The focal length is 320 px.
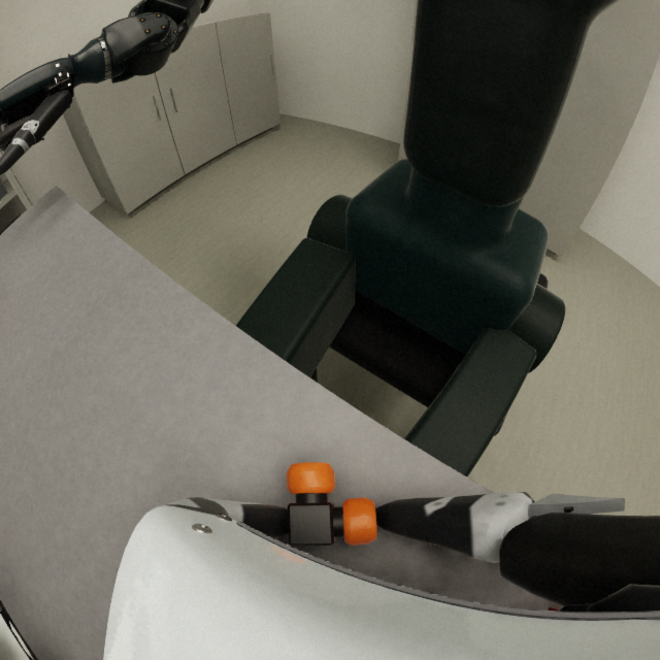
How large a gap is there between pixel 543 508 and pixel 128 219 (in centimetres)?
188.8

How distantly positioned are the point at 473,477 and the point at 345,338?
0.608 m

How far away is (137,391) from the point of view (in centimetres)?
14.1

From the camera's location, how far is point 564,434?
2.661ft

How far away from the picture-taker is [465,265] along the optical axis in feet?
1.000

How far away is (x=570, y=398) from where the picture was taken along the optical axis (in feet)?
2.871

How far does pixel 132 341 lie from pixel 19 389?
9.9 centimetres

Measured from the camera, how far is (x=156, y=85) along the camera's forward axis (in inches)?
41.85

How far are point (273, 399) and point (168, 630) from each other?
0.398 feet

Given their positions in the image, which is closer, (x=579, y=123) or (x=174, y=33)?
(x=174, y=33)

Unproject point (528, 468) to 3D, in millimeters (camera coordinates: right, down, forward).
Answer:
(587, 410, 768)

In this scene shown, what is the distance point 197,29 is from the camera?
0.998m

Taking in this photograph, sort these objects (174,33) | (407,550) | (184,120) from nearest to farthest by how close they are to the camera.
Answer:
(407,550), (174,33), (184,120)

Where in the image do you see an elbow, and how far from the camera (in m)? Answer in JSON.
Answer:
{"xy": [312, 520], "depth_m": 0.098}

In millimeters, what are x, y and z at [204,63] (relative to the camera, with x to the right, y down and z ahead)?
(-647, -1378, 1175)

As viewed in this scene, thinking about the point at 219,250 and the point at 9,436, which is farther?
the point at 219,250

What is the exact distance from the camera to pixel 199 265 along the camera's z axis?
3.957ft

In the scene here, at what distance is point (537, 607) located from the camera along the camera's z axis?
8.2cm
